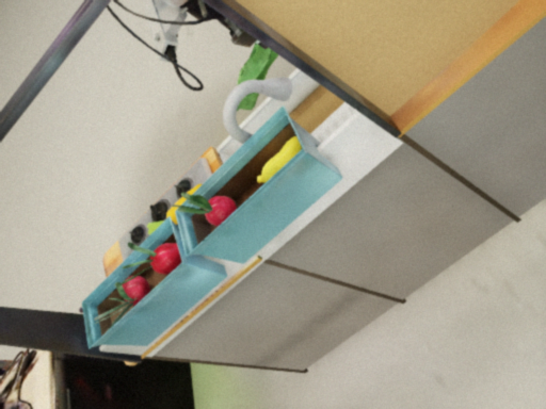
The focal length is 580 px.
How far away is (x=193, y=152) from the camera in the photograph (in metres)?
2.179

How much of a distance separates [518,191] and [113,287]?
837mm

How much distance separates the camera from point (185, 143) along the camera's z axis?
2.228 metres

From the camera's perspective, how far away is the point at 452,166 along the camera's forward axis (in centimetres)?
105.5

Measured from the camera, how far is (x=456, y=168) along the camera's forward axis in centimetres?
106.6

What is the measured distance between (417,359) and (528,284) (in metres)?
0.314

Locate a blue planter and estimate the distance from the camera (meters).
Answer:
(308, 175), 0.866 meters

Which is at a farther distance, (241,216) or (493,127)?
(493,127)

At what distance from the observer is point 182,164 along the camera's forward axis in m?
2.202

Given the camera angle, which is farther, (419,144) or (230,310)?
(230,310)

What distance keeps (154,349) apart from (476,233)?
74.2cm

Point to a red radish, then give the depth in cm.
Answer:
(212, 213), 90.2 cm

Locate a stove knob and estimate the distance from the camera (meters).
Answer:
[157,210], 1.226 meters

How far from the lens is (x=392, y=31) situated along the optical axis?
2.612 ft

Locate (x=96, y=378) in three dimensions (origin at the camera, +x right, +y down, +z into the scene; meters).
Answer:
(-0.484, 0.478, 1.600)

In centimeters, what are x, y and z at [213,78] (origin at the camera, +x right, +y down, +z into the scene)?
(-22.5, -48.0, 222.0)

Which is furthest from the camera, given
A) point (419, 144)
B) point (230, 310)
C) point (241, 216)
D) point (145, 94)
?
point (145, 94)

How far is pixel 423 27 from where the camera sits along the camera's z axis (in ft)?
2.662

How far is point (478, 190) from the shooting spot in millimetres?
1153

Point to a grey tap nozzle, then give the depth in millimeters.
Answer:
(230, 124), 882 millimeters

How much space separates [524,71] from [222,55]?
1477mm
